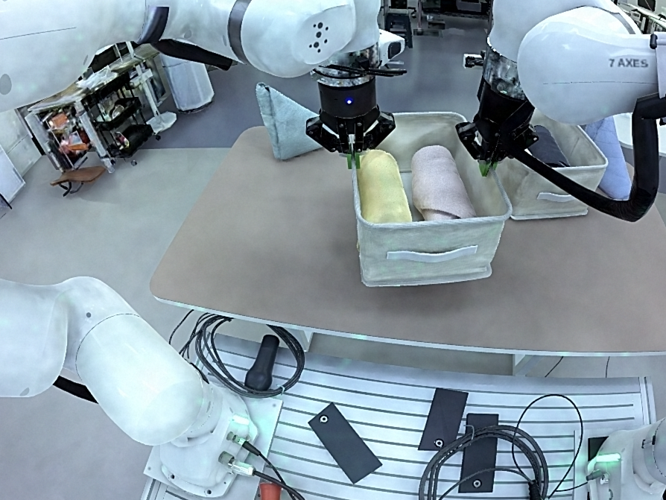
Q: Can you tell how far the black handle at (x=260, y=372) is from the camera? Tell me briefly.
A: Roughly 0.649 meters from the viewpoint.
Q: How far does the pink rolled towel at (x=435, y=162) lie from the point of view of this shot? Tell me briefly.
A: It's roughly 0.615 meters from the lens.
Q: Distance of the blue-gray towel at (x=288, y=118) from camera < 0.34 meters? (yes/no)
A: No.
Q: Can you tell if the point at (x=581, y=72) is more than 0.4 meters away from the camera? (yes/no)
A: No.
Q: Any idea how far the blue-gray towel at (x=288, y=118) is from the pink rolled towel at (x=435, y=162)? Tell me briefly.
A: My estimate is 0.381 meters.
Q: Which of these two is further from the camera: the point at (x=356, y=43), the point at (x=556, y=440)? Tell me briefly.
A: Looks like the point at (x=556, y=440).
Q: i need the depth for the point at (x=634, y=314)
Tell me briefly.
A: Close to 0.522 meters.
